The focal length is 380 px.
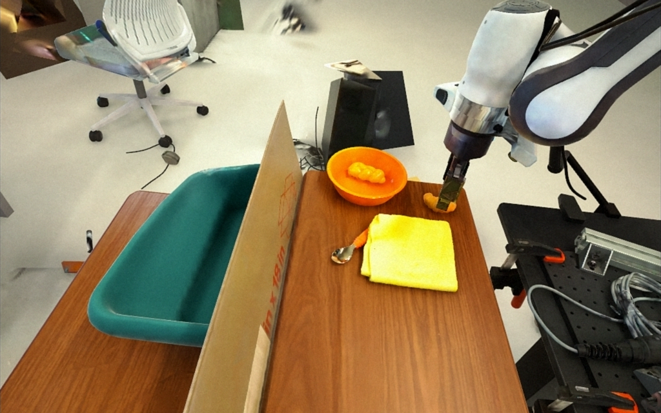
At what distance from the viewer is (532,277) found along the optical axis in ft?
2.295

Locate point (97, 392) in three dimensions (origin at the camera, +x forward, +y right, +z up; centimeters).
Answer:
(57.5, -35.3, -28.1)

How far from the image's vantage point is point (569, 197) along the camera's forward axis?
0.855m

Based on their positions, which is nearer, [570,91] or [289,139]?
[570,91]

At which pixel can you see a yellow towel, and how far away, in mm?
(388,241), 662 mm

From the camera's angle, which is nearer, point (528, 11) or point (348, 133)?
point (528, 11)

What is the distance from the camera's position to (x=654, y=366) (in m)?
0.571

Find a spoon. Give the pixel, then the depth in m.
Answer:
[343, 253], 0.654 m

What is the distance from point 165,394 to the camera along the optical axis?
58.1 cm

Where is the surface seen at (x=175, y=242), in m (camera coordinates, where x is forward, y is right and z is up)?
(0.704, -0.286, -0.068)

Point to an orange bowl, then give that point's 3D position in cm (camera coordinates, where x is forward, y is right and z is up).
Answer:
(379, 191), at (78.0, 10.1, 3.1)

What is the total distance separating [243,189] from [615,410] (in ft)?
2.404

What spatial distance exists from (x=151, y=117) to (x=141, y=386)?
1.797 meters

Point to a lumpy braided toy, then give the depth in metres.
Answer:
[353, 170], 0.788 metres

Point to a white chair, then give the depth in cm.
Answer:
(141, 32), 171.2 cm

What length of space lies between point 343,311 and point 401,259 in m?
0.138

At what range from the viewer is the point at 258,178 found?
54.0 cm

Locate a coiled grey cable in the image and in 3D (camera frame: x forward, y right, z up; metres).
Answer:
(627, 281), at (0.646, 0.505, -0.127)

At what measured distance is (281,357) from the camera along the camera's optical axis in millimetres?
517

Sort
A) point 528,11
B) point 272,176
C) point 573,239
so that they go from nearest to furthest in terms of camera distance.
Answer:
point 528,11
point 272,176
point 573,239

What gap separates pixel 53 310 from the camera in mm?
662

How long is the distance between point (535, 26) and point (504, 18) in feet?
0.129

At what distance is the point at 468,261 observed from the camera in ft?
2.197
